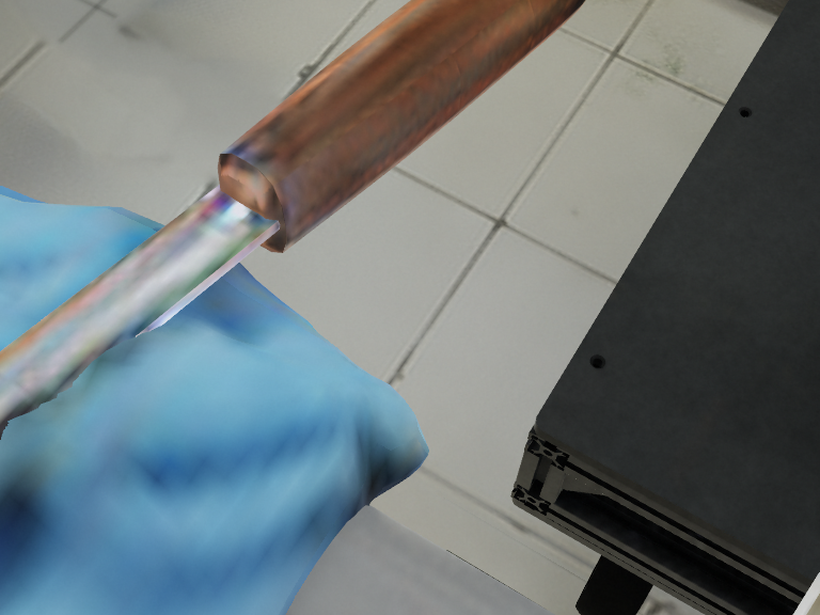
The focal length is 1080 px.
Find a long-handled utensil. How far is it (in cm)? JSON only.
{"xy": [371, 95], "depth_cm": 25.2}
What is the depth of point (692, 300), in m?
0.699
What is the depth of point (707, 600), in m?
0.715
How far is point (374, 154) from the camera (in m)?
0.256
